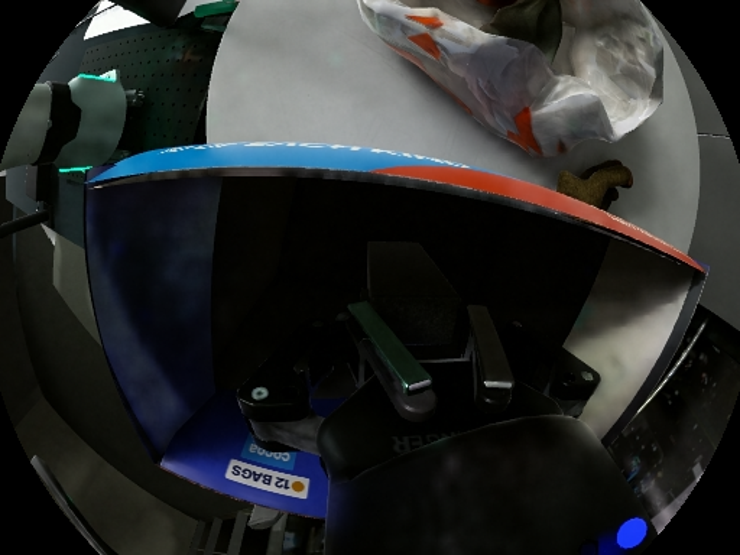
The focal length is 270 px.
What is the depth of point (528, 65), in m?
0.149
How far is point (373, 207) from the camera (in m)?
0.262
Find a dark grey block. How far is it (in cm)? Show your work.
Position in the image: (393, 275)
Edge pixels: (370, 293), (456, 293)
Apparent size = 456 − 370 = 86 px
Real size ≈ 4.8 cm
Depth = focal length × real size / apparent size = 270 × 4.8 / 86 = 15.1 cm
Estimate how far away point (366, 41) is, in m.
0.198
